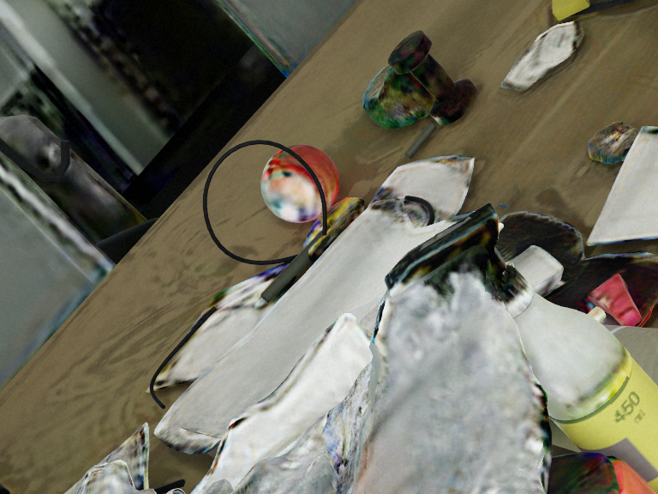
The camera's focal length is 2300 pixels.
- Which one is farther, camera-wise: the dark reddish-brown cylinder at (464, 94) or the translucent plastic bag at (483, 394)?
- The dark reddish-brown cylinder
- What's the camera depth reading for the point at (458, 459) (feet)?
- Roughly 4.5 ft
- Quick one: depth of the point at (412, 111) (feet)?
- Roughly 6.8 ft
